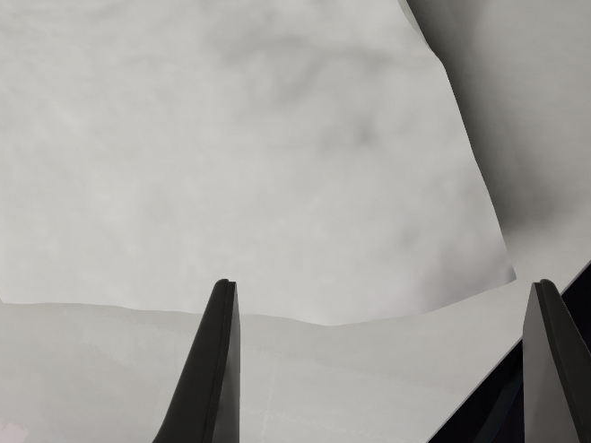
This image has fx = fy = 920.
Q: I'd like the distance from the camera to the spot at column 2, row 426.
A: Somewhere near 450 mm.
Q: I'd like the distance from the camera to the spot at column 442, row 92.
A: Somewhere near 202 mm.
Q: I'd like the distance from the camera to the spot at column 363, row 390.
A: Somewhere near 358 mm.
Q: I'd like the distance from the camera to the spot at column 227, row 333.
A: Somewhere near 129 mm.
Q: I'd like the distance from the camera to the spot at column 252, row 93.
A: Somewhere near 202 mm.
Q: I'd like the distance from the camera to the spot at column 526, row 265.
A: Somewhere near 271 mm.
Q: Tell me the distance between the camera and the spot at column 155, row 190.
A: 243 mm, roughly.
